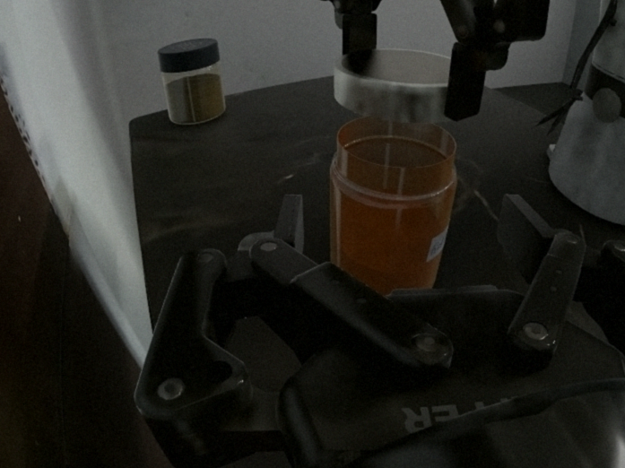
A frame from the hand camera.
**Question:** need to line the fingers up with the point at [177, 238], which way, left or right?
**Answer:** Left

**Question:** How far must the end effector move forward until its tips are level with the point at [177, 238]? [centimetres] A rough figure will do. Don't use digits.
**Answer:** Thirteen centimetres

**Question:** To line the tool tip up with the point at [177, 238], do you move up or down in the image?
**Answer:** Down

